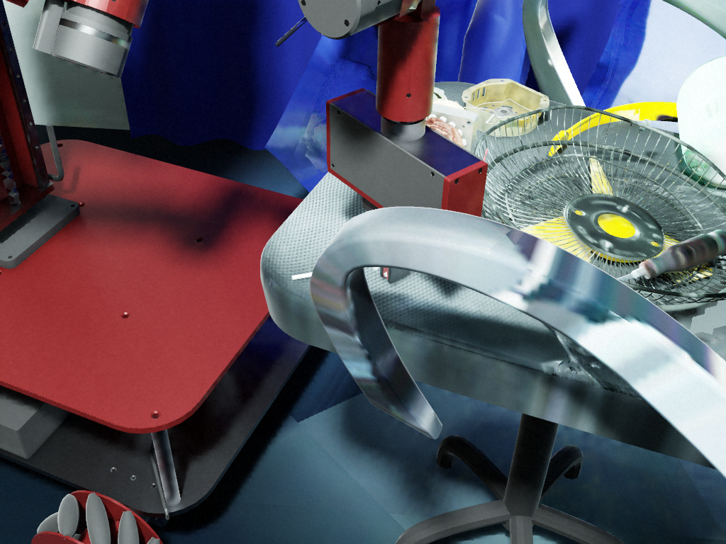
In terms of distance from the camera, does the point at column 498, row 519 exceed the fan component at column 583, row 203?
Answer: yes
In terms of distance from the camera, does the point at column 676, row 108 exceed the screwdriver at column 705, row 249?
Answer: yes
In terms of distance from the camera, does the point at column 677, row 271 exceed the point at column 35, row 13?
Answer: no
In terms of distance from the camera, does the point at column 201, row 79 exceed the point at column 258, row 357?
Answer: yes
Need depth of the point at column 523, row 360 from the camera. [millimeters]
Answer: Roughly 728 mm.
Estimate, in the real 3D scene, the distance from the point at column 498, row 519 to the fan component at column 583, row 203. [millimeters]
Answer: I get 553 mm.
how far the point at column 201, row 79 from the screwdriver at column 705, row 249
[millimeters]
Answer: Looks like 1560 mm.
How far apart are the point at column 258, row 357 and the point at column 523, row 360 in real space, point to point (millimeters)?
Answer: Somewhere around 732 mm.
